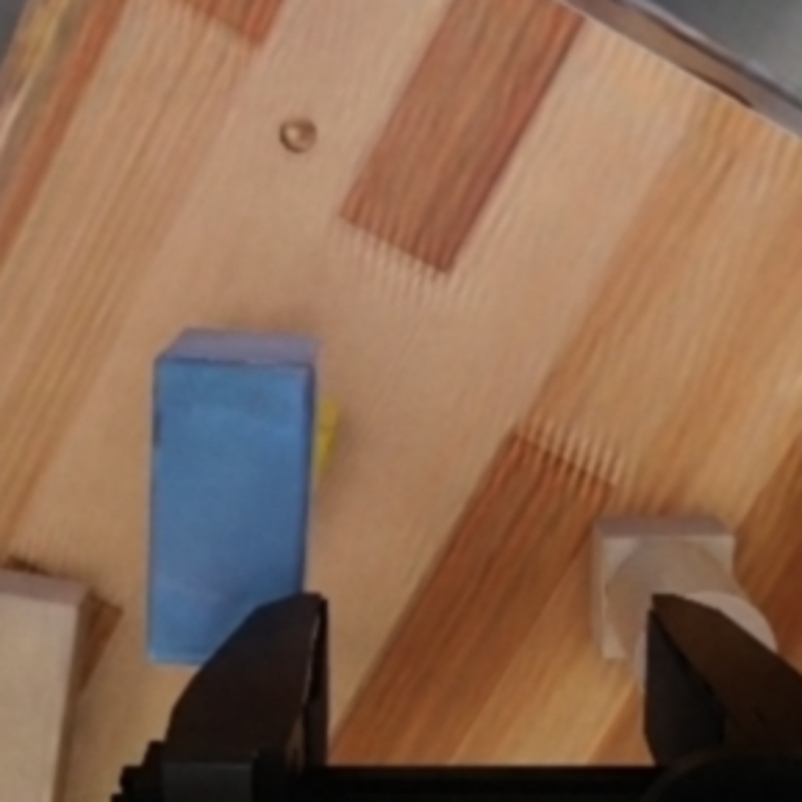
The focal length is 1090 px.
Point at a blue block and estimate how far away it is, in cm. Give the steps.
Position in the image: (209, 539)
Edges: (149, 495), (313, 500)
Size in the image = sqrt((313 - 149)^2 + (500 - 495)^2) = 164 px
Physical size: about 3.0 cm
Distance from the camera = focal length * physical size / size in the image = 1090 * 3.0 / 164 = 19.9 cm
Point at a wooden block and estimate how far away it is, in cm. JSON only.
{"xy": [703, 534], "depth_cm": 25.0}
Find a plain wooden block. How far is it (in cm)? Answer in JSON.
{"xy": [29, 634], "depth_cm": 25.1}
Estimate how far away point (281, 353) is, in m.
0.20
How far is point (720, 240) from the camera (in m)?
0.25
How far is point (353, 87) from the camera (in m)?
0.24
